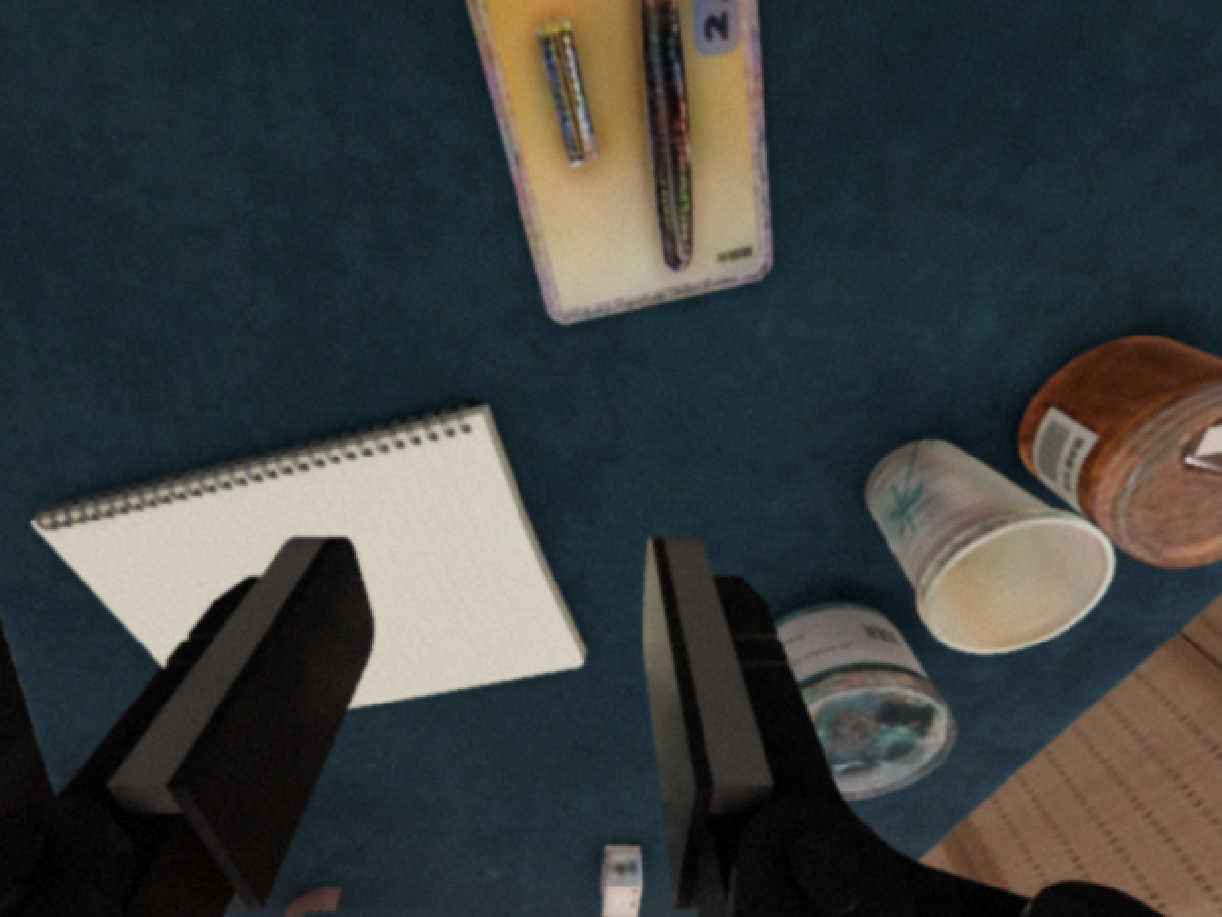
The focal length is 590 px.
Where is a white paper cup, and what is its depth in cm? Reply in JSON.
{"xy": [978, 561], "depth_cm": 29.4}
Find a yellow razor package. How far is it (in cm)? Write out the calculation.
Pixel: (599, 65)
Opposite edges: (498, 123), (761, 65)
Apparent size = sqrt((761 - 498)**2 + (123 - 65)**2) = 269 px
Physical size ~ 9.8 cm
Depth = focal length * physical size / apparent size = 590 * 9.8 / 269 = 21.5 cm
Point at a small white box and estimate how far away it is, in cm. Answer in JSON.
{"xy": [624, 858], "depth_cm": 49.1}
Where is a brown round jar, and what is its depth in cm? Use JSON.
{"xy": [1053, 433], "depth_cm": 27.3}
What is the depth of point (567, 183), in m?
0.234
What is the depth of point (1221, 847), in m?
0.689
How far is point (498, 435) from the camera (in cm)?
29.8
